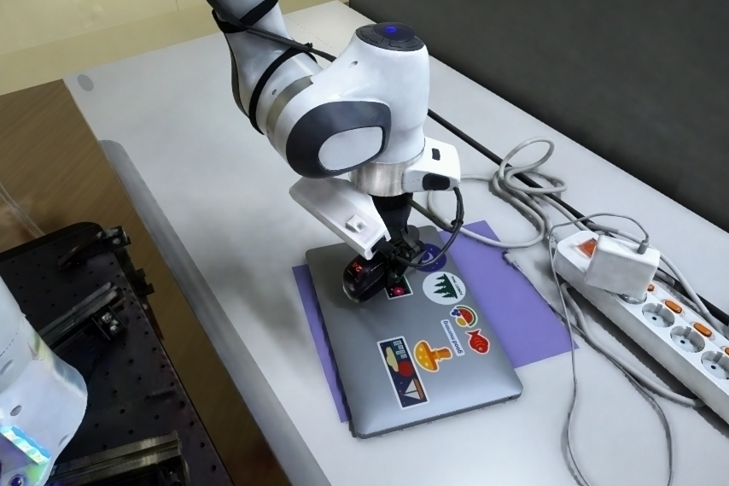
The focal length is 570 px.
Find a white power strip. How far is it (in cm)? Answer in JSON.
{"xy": [700, 371], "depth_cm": 66.1}
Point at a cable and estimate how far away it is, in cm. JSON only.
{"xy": [509, 256], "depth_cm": 85.6}
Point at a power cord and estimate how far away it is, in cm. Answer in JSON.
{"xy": [686, 401], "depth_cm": 67.7}
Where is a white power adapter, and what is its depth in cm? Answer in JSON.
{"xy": [609, 260], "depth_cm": 71.6}
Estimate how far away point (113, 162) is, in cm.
107.6
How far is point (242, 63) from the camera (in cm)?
59.0
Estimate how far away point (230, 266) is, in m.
0.864
